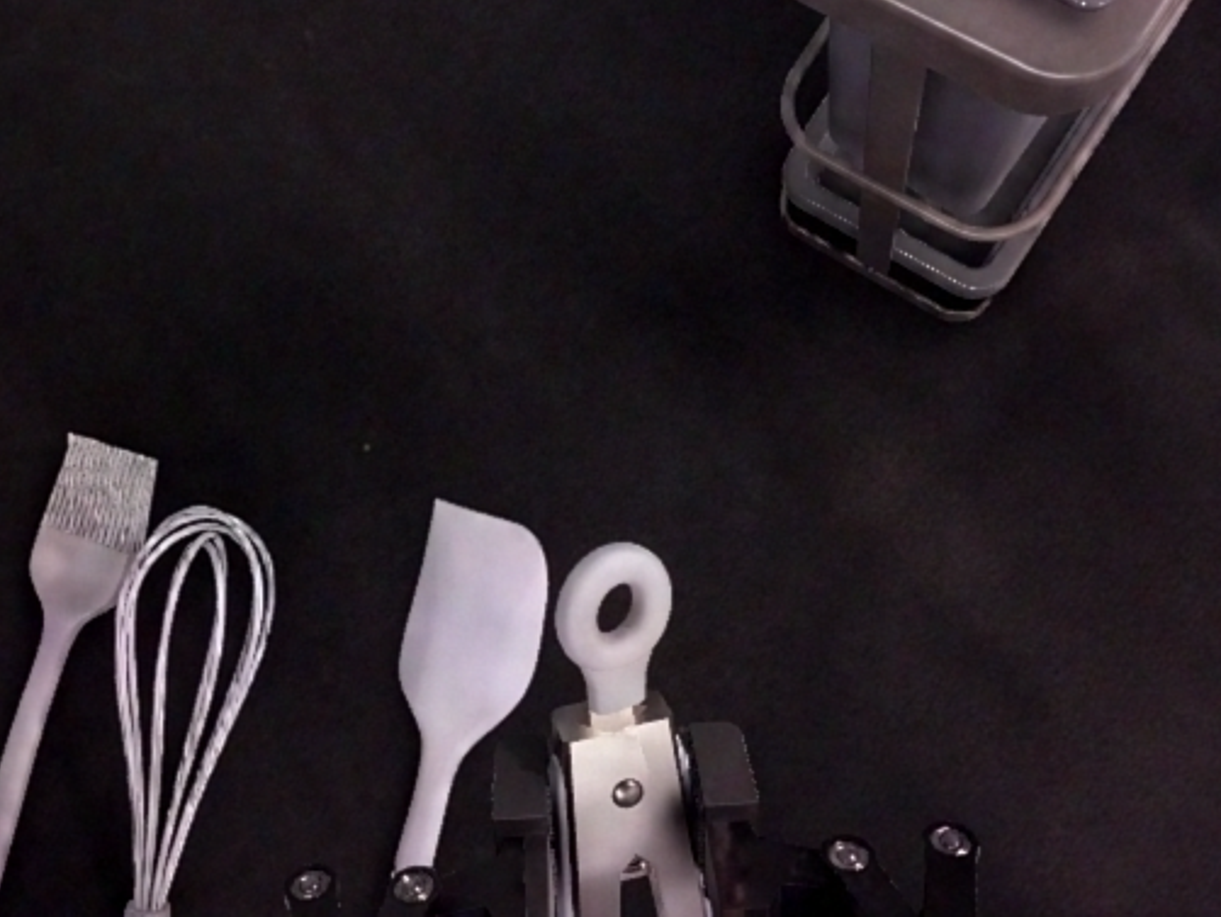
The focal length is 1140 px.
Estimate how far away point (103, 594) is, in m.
0.351
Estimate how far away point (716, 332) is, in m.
0.327
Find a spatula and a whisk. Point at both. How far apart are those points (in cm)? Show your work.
Spatula: pixel (458, 655), depth ≈ 32.7 cm
Whisk: pixel (144, 869), depth ≈ 32.4 cm
Difference across the image ≈ 10.8 cm
Depth difference = 32.7 − 32.4 = 0.3 cm
Total distance = √(difference across the image² + depth difference²) = √(10.8² + 0.3²) = 10.8 cm
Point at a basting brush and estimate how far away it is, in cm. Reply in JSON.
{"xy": [100, 494], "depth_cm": 35.6}
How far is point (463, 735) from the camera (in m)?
0.323
